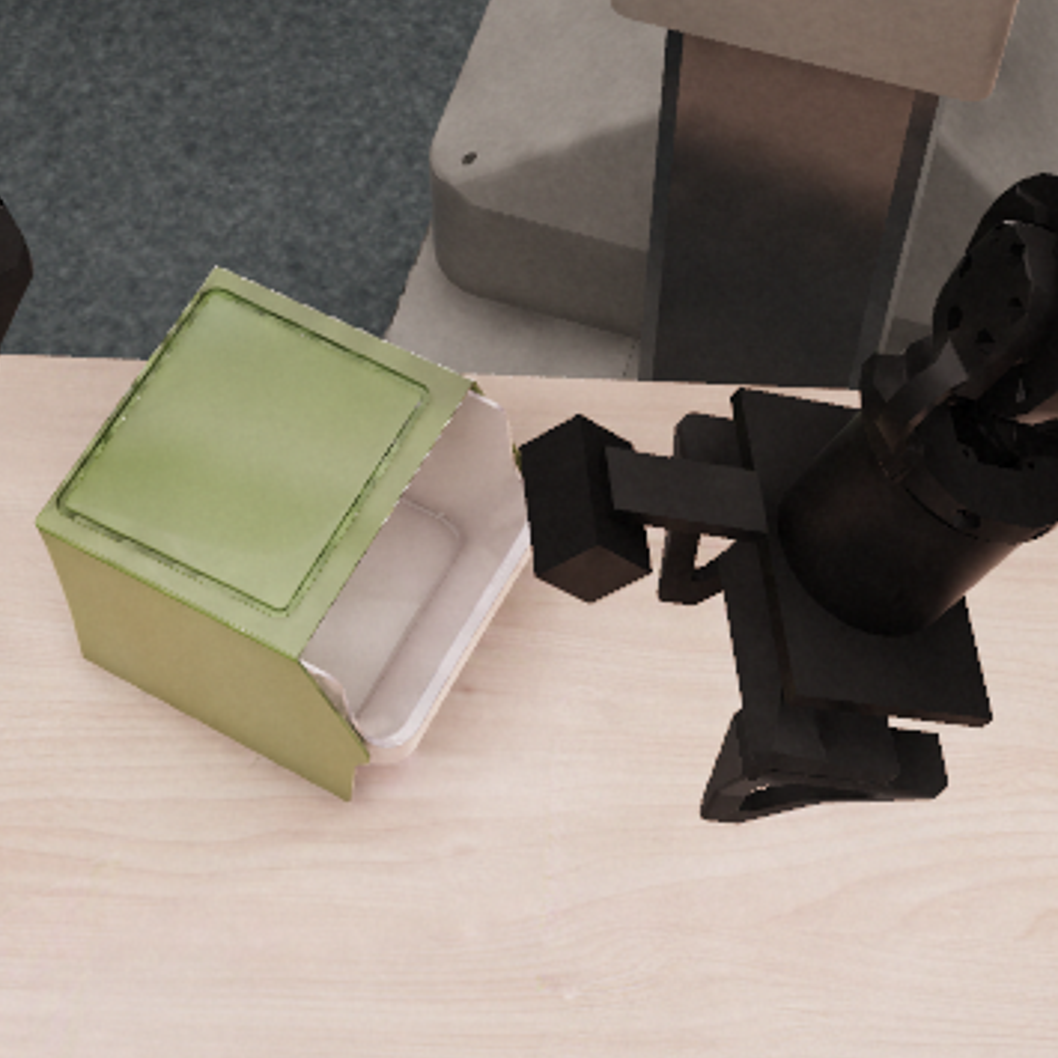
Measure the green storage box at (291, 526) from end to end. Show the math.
Actual span ≈ 17.5 cm
Edges: (107, 417), (479, 639)
Span in the image = √((479 - 107)² + (639 - 417)²) = 433 px
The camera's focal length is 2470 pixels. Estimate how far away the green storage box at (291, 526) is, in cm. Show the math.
Depth = focal length · actual span / span in the image = 2470 · 17.5 / 433 = 99.8 cm
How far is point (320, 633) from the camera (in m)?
1.068
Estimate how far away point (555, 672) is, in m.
1.071
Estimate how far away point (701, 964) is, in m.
1.008
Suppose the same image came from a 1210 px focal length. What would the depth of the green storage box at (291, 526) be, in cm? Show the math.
Depth = focal length · actual span / span in the image = 1210 · 17.5 / 433 = 48.9 cm
